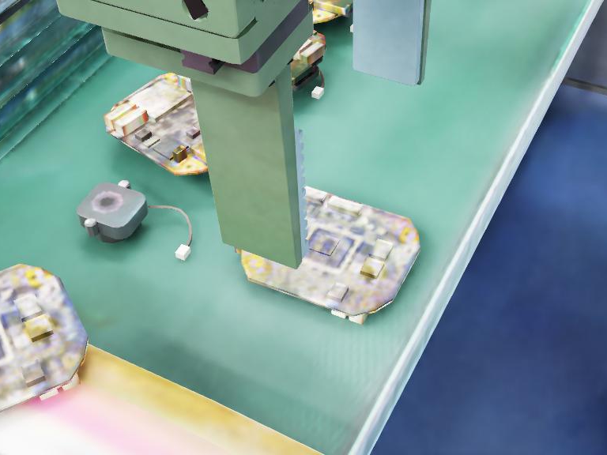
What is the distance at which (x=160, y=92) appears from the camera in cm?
36.9

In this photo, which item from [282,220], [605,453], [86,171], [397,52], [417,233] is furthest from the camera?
[605,453]

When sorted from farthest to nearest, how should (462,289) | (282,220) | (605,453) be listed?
1. (462,289)
2. (605,453)
3. (282,220)

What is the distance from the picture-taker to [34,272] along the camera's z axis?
27.3cm

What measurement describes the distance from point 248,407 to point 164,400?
4.6 cm

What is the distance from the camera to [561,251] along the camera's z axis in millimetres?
1393

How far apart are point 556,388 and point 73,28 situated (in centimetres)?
98.3

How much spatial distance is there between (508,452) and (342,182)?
89.7cm

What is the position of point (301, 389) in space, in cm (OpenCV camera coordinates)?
(-0.1, 5.0, 29.1)

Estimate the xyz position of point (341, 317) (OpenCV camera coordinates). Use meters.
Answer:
(0.012, 0.030, 0.310)

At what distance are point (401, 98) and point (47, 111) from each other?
0.486 feet

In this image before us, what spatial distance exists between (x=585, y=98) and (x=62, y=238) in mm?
1437

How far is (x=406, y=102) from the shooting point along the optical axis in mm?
386

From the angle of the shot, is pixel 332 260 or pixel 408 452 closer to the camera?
pixel 332 260

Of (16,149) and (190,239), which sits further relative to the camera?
(16,149)

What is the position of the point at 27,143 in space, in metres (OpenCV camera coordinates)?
(-0.112, -0.034, 0.378)

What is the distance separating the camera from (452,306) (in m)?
1.33

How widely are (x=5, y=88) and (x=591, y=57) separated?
55.36 inches

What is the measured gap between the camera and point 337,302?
30.6cm

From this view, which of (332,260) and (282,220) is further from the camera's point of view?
(332,260)

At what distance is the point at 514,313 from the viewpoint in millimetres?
1316

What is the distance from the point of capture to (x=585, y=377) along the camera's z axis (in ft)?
4.06

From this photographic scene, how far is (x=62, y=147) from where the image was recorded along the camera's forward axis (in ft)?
1.23
